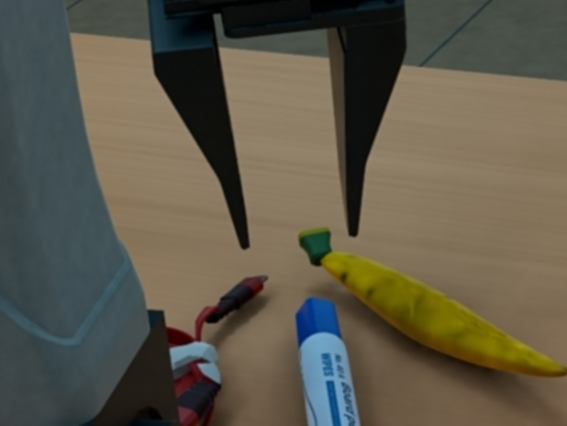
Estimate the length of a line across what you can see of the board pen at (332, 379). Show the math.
Actual size ≈ 1.8 cm
Edges: (302, 384), (351, 377)
Size in pixels = √((351 - 302)² + (384 - 377)²) = 49 px
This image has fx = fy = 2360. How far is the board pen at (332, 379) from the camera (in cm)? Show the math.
Depth = focal length × actual size / size in pixels = 2360 × 1.8 / 49 = 86.7 cm
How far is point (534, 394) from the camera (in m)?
0.867
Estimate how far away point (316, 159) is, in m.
1.077
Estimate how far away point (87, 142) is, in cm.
60.4
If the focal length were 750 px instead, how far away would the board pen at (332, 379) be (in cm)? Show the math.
Depth = focal length × actual size / size in pixels = 750 × 1.8 / 49 = 27.6 cm
